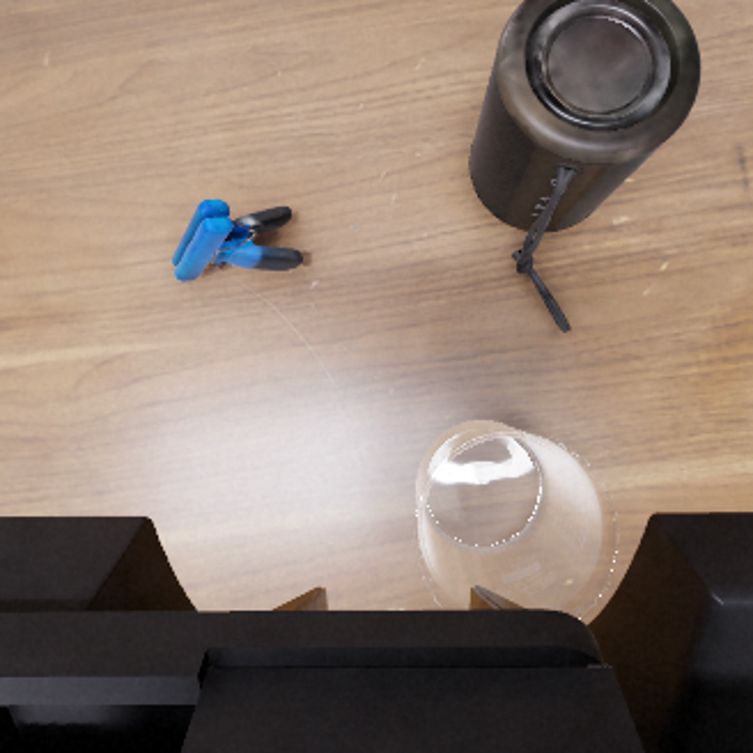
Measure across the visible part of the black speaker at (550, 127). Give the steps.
True size ~ 7.1 cm
Edge pixels: (485, 91), (633, 172)
Size in pixels = sqrt((633 - 485)**2 + (172 - 91)**2) = 169 px
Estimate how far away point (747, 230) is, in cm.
30.1
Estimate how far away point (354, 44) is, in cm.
32.1
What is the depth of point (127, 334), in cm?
30.4
